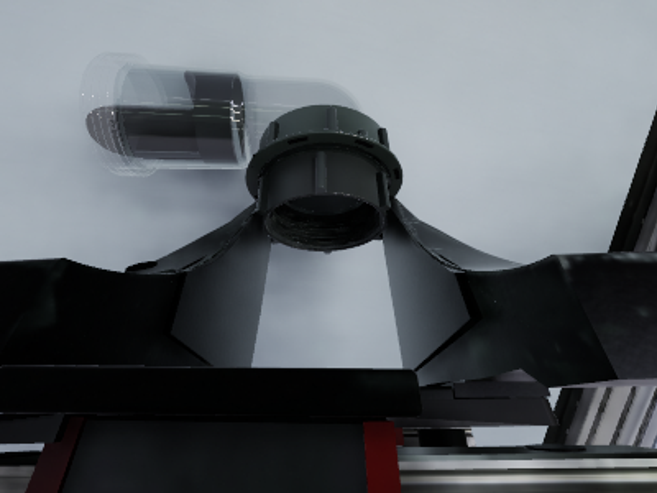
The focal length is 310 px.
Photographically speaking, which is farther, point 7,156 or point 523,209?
point 523,209

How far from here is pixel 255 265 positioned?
0.414ft

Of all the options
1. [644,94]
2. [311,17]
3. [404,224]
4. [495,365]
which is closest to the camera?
[495,365]

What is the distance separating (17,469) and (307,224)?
0.413 feet

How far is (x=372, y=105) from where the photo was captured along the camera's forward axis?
7.30 inches

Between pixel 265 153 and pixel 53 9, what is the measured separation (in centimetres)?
14.7

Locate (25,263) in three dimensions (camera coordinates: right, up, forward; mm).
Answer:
(-35, -1, 37)

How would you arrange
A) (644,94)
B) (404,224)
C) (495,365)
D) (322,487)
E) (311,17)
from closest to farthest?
1. (322,487)
2. (495,365)
3. (404,224)
4. (311,17)
5. (644,94)

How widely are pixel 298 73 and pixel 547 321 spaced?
0.588 feet

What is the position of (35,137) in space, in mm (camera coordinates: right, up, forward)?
(-159, 62, 163)

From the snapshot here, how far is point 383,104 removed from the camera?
18.6 cm

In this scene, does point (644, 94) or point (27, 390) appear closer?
point (27, 390)

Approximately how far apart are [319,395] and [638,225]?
374 millimetres

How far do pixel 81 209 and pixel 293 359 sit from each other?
0.167 meters

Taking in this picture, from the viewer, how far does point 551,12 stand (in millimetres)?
181

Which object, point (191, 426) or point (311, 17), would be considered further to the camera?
point (311, 17)

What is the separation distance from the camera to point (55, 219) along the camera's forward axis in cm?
18.1

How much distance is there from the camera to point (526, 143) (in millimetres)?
213

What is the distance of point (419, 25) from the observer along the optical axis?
17.2 centimetres

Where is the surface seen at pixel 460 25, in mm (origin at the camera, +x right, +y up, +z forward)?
(84, 141, 175)

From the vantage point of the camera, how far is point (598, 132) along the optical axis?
219 millimetres

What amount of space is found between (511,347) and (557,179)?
239 millimetres

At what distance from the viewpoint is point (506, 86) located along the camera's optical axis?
19.5cm
